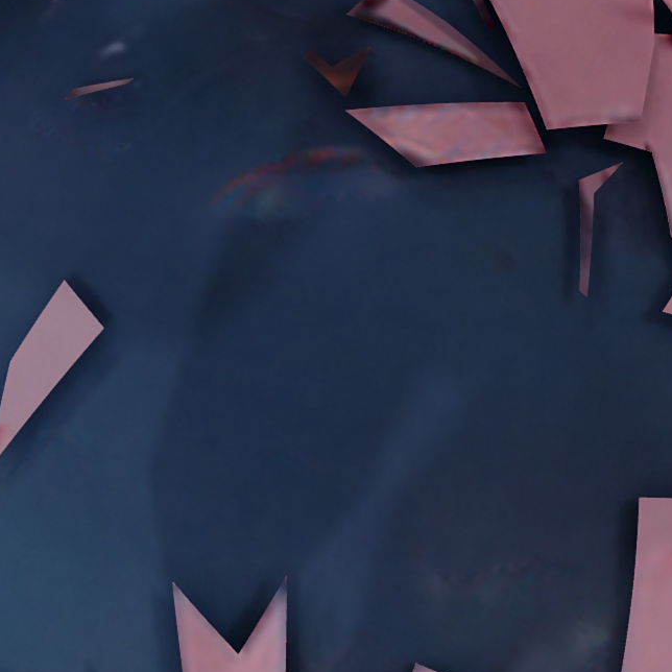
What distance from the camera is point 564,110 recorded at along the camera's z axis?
98 mm

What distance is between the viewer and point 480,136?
102mm

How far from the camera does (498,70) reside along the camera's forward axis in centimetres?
10.5

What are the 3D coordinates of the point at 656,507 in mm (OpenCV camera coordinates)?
(78, 38, 102)

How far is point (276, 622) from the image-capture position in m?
0.099

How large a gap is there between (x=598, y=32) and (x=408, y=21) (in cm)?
4.6

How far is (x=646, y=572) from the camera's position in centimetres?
10.2

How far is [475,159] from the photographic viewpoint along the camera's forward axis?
0.102 metres

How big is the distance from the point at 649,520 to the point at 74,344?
138 mm

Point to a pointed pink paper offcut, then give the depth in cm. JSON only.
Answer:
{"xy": [49, 357], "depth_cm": 10.0}

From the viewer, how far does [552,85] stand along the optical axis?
9.8cm

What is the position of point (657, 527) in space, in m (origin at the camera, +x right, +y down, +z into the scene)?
(0.079, 0.043, 0.102)

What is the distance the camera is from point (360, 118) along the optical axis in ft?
0.334

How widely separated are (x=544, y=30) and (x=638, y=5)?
34mm

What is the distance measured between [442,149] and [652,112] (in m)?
0.058
